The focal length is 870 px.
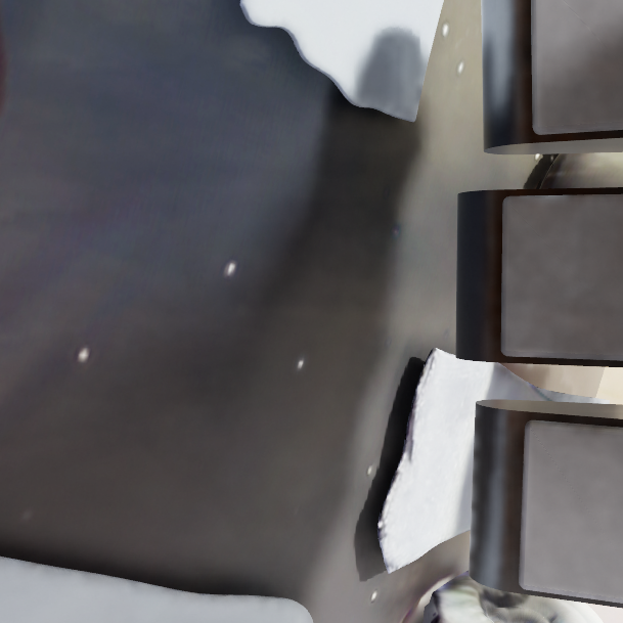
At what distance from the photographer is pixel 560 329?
140 mm

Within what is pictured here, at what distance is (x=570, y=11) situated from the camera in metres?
0.135

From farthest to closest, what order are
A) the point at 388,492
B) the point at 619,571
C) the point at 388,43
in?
the point at 388,492 → the point at 388,43 → the point at 619,571

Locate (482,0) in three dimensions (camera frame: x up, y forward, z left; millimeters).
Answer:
(52, 146, -29)

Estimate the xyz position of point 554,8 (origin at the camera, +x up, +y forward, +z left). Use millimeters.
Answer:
(47, 135, -38)

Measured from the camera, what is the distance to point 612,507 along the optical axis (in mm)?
133

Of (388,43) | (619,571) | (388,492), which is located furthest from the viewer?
(388,492)

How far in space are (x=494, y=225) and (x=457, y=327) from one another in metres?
0.019

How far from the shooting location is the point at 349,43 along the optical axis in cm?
14.6

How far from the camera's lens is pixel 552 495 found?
13.6 cm

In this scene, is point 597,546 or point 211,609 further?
point 211,609

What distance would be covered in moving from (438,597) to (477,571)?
95mm

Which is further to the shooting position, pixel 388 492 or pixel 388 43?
pixel 388 492

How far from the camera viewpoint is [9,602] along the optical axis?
12.1 cm

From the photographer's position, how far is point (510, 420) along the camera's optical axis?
0.140m

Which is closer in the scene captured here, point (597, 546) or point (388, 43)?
point (597, 546)

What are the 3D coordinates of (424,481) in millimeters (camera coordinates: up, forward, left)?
(-39, 204, -26)

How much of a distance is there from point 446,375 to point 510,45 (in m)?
0.083

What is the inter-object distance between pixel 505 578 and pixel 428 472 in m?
0.064

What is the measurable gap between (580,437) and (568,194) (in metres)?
0.039

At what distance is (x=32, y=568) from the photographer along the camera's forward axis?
123mm

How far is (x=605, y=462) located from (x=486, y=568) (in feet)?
0.085

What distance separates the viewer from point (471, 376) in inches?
8.19
